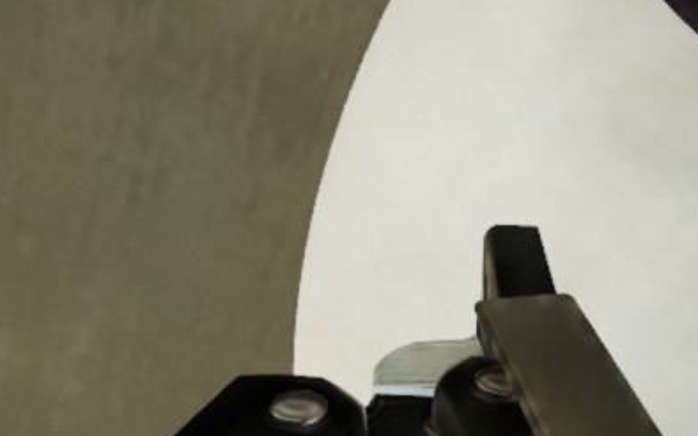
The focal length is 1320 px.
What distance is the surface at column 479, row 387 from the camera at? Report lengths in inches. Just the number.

4.6

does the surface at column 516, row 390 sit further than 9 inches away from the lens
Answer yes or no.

No.

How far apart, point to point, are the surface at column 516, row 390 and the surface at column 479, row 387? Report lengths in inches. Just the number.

0.6

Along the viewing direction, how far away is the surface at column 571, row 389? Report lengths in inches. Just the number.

4.1

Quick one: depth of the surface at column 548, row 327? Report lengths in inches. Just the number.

4.4

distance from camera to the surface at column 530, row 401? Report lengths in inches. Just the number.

4.0

